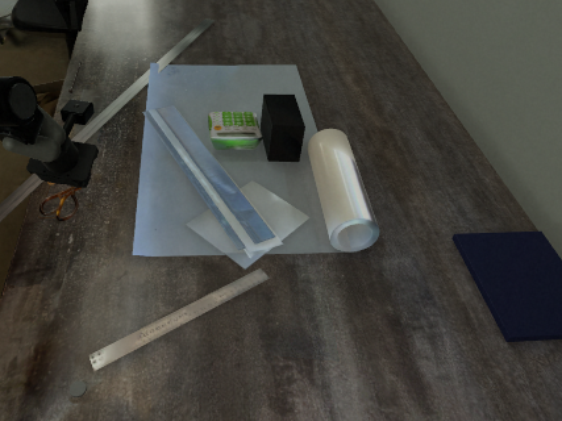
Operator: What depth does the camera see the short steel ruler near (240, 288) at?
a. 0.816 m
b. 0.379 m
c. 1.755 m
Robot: a.
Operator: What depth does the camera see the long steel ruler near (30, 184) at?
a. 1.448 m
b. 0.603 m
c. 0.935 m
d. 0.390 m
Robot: c.
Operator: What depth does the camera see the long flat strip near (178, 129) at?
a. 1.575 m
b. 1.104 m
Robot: b.
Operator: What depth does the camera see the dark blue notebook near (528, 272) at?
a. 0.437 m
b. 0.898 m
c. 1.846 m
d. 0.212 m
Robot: b.
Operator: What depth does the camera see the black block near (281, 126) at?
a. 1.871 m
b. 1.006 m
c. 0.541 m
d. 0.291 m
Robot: b.
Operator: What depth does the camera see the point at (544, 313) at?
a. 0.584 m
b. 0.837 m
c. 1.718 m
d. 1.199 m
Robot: b.
